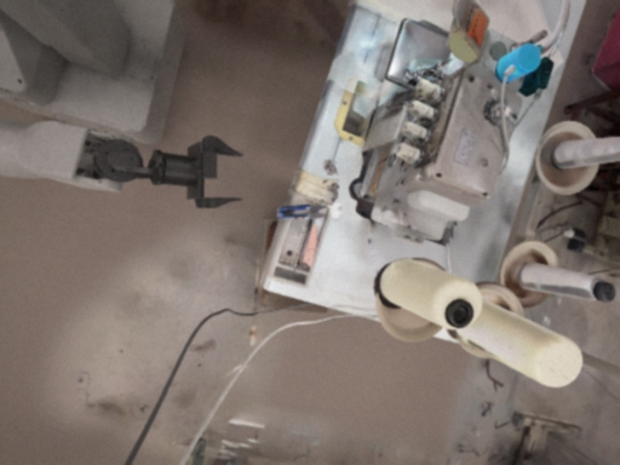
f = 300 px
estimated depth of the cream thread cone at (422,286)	13 inches
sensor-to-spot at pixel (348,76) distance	24 inches
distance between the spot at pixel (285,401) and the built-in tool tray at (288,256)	44 inches
